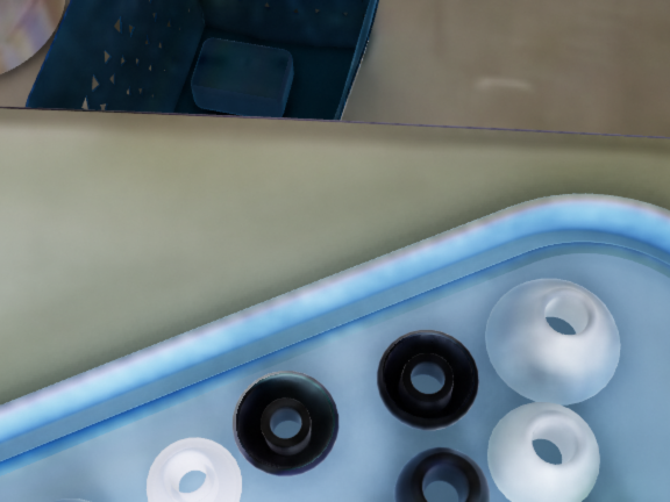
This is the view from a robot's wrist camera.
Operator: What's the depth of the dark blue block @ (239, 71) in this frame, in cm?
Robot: 103.6
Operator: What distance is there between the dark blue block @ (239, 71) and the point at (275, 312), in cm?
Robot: 92.0
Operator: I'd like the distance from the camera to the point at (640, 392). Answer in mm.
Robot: 139
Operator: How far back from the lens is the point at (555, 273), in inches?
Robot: 5.8
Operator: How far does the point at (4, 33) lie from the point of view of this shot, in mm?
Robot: 1045
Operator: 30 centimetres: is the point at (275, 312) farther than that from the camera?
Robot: No
